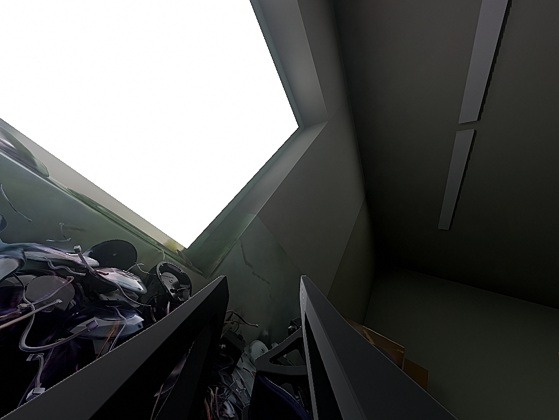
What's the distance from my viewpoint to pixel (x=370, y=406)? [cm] 2.5cm
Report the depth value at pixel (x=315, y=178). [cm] 117.7cm
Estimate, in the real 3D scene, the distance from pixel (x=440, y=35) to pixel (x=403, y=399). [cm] 179.3cm
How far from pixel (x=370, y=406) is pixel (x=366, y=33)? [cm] 182.9cm
